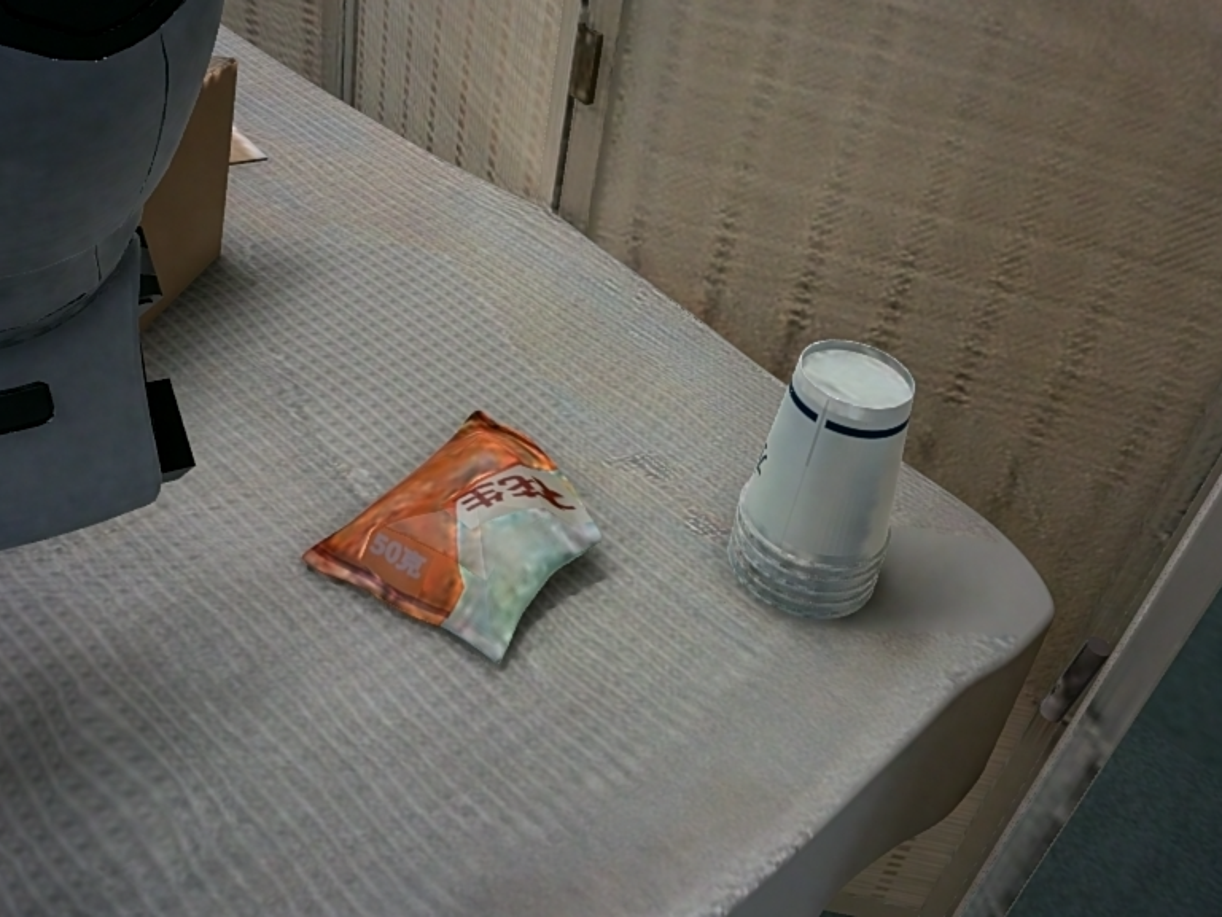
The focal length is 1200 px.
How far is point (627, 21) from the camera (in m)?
0.725
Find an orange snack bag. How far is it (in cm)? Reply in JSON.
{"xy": [463, 577], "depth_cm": 51.2}
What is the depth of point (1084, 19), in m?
0.698
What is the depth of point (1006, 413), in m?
0.863
